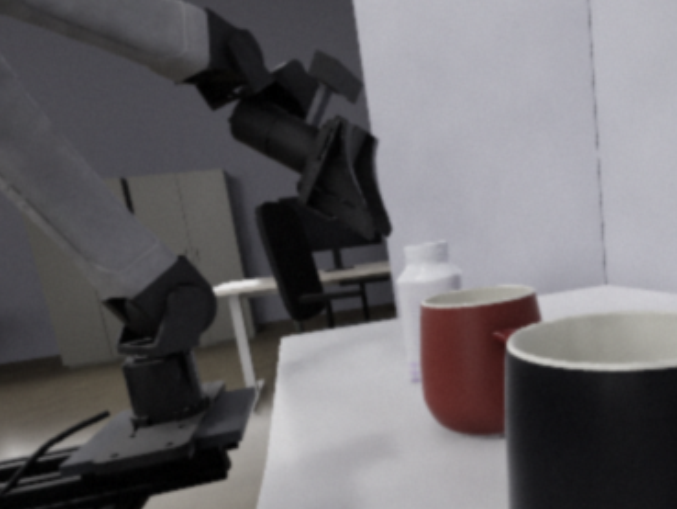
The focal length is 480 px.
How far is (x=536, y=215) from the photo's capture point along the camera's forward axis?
2.765ft

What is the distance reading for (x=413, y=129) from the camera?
0.885 meters

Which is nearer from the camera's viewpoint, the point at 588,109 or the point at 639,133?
the point at 639,133

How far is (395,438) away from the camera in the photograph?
1.028 feet

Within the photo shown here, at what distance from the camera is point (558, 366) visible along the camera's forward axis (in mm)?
132

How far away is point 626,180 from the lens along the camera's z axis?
0.737 meters

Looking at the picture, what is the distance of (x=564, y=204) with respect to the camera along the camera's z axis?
0.831m

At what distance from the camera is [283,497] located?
0.867 feet

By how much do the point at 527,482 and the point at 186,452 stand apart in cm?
32.6

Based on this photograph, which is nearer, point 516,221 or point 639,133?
point 639,133

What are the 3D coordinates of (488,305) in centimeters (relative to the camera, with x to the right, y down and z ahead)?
(9.3, 3.1, 27.8)

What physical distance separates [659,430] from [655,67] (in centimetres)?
73.0

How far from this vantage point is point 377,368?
0.505 m

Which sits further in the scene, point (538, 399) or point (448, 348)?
point (448, 348)

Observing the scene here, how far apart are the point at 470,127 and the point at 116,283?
64.2 cm

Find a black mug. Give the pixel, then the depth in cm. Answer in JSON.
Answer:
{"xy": [665, 475], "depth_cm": 11.2}

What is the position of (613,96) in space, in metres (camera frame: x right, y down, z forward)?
(0.460, -0.262, 0.758)

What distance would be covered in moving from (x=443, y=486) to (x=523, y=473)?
10.4 cm
